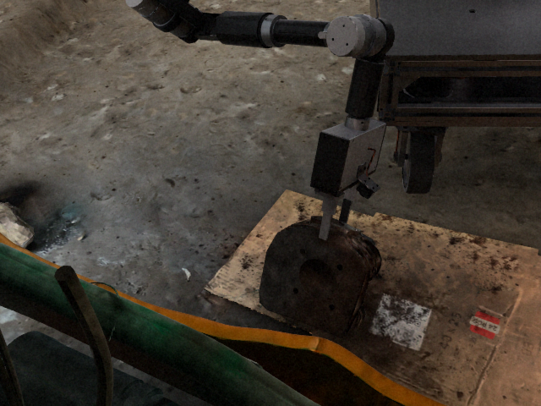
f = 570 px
Of the two, the finned engine cylinder located at x=329, y=277 and the surface at x=506, y=138, the farther is the surface at x=506, y=138.
The distance between the camera and the surface at x=507, y=308 comes out to 0.993 m.
In this image, the depth of the surface at x=161, y=142 is roughly 1.402 m.
Measured in 3D, the distance from the surface at x=496, y=339 to the finned engine cylinder located at x=329, y=277 is 0.301 m.
Checking the surface at x=160, y=216 against the surface at x=496, y=339, the farther from the camera turns out to be the surface at x=160, y=216.
Along the camera's viewing axis, the surface at x=489, y=299 is 1.007 m out.
